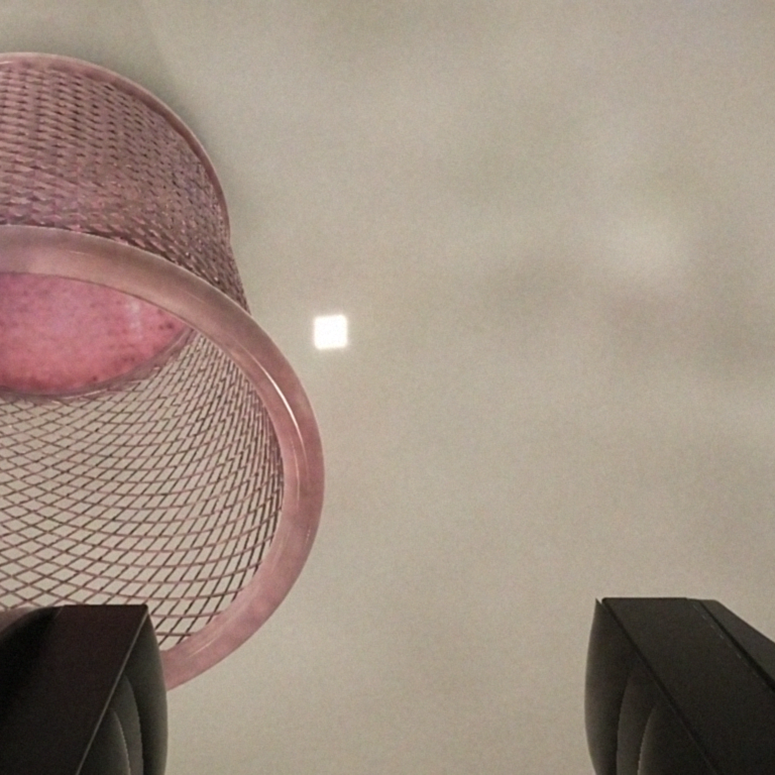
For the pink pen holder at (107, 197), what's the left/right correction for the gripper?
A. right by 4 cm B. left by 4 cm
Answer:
B
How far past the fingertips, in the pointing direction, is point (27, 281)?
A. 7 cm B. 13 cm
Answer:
B
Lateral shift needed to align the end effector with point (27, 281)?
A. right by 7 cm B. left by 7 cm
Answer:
B
